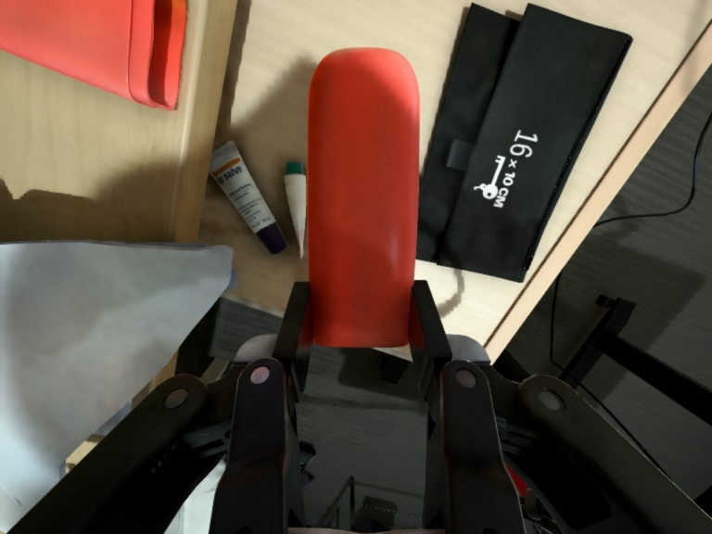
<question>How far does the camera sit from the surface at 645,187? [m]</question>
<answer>0.879 meters</answer>
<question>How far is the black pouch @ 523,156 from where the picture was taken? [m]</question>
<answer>0.178 meters</answer>
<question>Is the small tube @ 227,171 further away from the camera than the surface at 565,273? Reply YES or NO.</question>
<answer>NO</answer>
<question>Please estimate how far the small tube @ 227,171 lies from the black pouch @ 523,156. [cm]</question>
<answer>21.1 centimeters</answer>
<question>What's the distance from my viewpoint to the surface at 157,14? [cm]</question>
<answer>9.7 centimeters</answer>
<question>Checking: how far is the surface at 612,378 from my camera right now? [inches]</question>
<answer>46.3 inches</answer>
